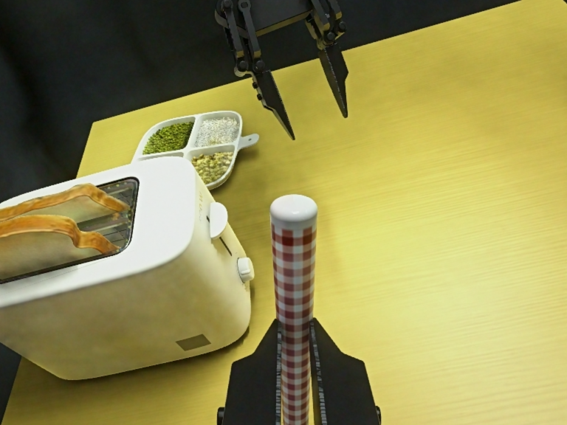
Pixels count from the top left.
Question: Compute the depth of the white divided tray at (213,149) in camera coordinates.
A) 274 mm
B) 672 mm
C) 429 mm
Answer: B) 672 mm

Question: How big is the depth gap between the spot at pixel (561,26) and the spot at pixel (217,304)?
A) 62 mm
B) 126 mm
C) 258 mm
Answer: C) 258 mm

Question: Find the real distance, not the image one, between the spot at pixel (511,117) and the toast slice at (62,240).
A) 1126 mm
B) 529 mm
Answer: B) 529 mm

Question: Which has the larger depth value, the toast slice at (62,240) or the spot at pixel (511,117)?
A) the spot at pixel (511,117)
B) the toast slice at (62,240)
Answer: A) the spot at pixel (511,117)

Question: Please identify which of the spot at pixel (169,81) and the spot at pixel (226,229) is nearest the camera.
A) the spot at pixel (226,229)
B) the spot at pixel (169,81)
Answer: A) the spot at pixel (226,229)

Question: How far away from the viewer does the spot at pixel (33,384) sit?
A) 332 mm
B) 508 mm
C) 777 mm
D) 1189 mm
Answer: B) 508 mm

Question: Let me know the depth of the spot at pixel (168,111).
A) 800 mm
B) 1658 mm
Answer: A) 800 mm

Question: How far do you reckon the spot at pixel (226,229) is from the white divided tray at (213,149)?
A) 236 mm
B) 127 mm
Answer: A) 236 mm

